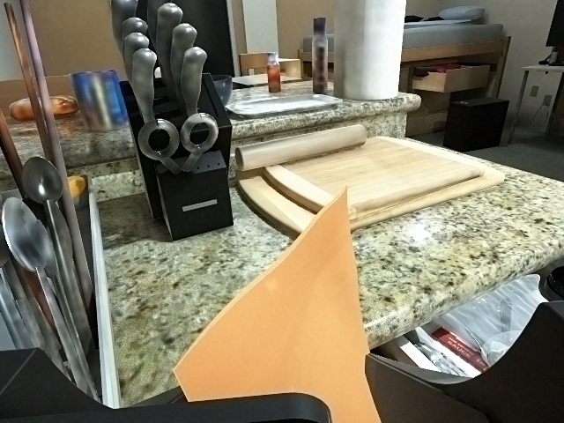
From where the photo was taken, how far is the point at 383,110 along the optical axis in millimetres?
834

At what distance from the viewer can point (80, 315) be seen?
23.8cm

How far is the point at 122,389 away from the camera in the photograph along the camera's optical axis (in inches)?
11.66

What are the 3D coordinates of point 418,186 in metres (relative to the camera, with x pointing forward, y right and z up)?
(0.558, 0.220, 0.041)

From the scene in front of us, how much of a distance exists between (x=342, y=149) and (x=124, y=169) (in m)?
0.442

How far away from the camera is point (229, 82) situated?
74.8 centimetres

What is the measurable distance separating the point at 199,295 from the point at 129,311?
0.250 ft

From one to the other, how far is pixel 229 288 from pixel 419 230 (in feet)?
0.934

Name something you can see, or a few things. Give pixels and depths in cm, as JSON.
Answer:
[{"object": "cutting board", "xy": [381, 172], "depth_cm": 62.4}, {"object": "kitchen scissors", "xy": [150, 152], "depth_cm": 41.2}, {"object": "chopstick", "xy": [54, 141], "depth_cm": 27.2}, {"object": "paper towel roll", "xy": [360, 21], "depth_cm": 76.3}]

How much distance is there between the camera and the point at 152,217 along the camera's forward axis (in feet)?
1.936

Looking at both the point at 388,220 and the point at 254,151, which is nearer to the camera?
the point at 388,220

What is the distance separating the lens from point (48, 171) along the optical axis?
0.237 metres

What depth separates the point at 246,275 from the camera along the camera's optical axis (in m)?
0.429

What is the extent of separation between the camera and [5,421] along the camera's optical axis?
0.125 feet

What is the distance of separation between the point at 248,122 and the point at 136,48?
36.1 centimetres

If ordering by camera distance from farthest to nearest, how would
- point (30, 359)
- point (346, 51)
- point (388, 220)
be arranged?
point (346, 51)
point (388, 220)
point (30, 359)

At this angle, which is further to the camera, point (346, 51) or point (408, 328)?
point (346, 51)

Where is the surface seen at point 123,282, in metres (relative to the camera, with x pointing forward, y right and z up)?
(0.431, -0.197, -0.089)
